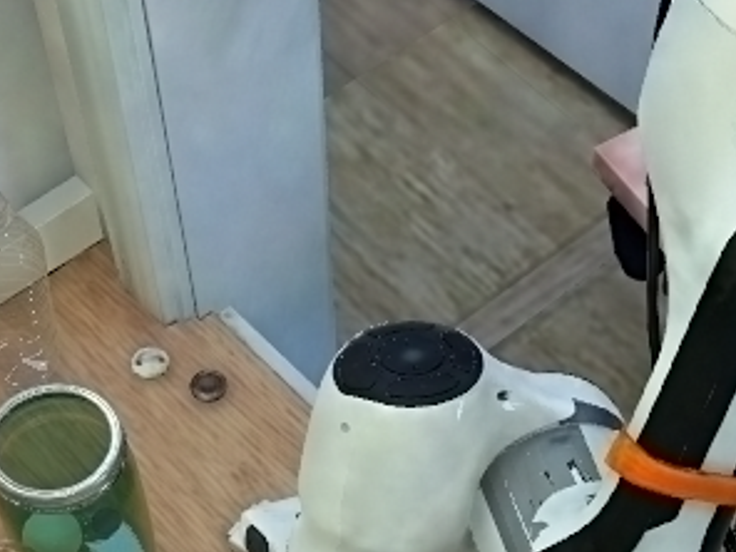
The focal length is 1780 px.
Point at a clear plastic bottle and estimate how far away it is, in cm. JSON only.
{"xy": [16, 341], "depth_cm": 126.8}
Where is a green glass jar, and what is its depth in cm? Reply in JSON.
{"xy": [78, 438], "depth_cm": 120.3}
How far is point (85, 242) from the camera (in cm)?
139.0
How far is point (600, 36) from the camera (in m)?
2.43
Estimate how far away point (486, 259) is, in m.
2.35
